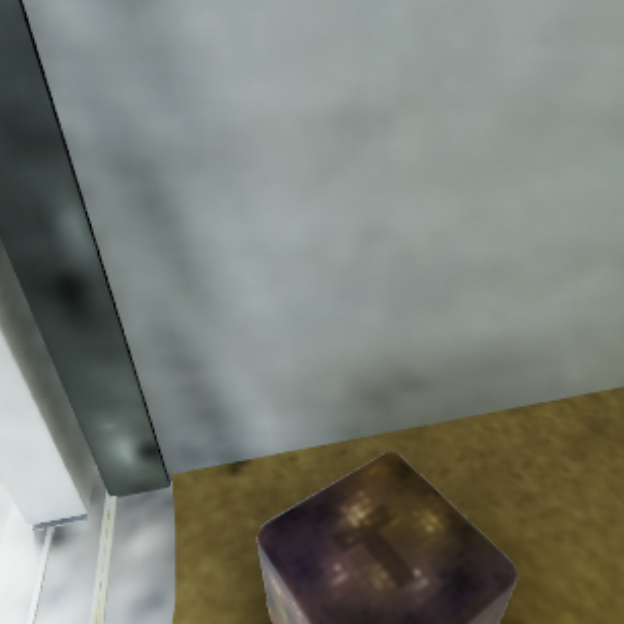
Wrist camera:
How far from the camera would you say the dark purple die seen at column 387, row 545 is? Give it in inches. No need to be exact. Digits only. 4
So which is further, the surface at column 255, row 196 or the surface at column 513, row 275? surface at column 513, row 275
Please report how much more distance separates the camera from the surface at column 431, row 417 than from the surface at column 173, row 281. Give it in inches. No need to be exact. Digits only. 2
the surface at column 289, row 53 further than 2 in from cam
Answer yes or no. yes
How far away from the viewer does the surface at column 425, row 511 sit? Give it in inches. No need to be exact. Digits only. 4
